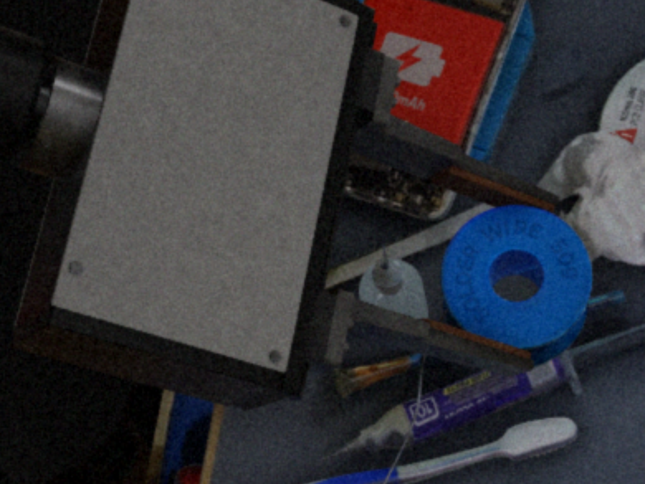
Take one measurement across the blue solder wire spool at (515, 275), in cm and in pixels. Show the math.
Physical span ≈ 5.7 cm
Edges: (448, 245), (587, 309)
Span in the image = sqrt((587 - 448)^2 + (309 - 245)^2) = 153 px
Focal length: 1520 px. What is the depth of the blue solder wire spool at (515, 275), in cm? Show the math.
Depth = focal length * physical span / span in the image = 1520 * 5.7 / 153 = 56.6 cm
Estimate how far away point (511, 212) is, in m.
0.571
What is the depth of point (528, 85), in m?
0.718
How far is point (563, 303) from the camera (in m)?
0.560
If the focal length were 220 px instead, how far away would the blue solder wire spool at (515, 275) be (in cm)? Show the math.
Depth = focal length * physical span / span in the image = 220 * 5.7 / 153 = 8.2 cm
